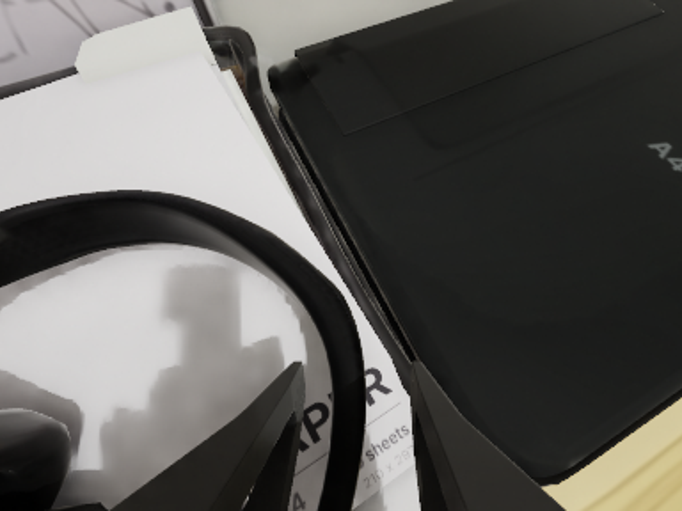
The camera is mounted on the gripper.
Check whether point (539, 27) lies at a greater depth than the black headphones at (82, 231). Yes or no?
yes
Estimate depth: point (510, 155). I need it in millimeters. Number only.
226
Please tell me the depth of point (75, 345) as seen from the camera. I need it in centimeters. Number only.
18.1
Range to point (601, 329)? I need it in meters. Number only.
0.174
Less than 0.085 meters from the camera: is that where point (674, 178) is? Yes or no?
no
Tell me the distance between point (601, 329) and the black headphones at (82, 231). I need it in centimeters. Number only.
24.7
